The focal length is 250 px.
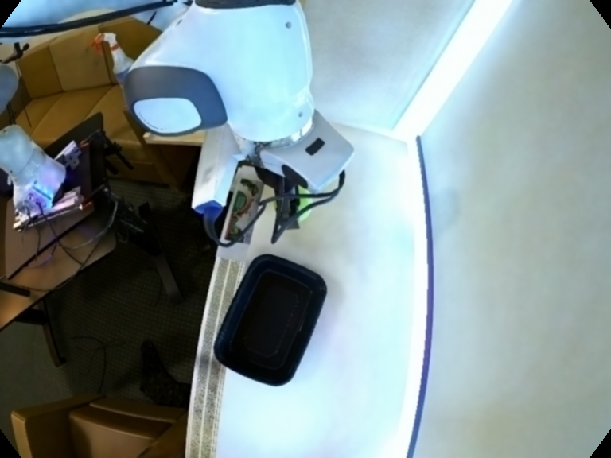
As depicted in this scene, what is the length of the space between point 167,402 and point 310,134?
1374 mm

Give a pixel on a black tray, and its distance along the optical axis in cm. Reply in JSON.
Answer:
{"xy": [265, 301], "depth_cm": 45.9}

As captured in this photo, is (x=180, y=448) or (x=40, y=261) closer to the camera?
(x=40, y=261)

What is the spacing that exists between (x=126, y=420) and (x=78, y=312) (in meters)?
0.82

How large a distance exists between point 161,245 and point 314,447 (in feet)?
3.78

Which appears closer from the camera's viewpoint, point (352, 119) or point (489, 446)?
point (489, 446)

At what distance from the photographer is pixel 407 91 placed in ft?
1.69

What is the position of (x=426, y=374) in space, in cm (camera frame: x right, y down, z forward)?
(23.5, 28.3, 39.2)

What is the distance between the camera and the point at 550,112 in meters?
0.20

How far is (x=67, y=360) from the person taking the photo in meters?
0.87

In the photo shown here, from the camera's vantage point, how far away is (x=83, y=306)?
1022mm

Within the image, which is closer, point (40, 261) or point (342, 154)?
point (342, 154)

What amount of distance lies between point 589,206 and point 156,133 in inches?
18.12

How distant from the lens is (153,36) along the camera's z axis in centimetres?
87.2

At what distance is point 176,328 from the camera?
3.576 ft

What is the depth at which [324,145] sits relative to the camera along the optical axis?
23.6cm

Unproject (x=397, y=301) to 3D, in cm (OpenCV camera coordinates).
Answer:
(19.5, 15.5, 49.5)

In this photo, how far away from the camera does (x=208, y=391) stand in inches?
20.36
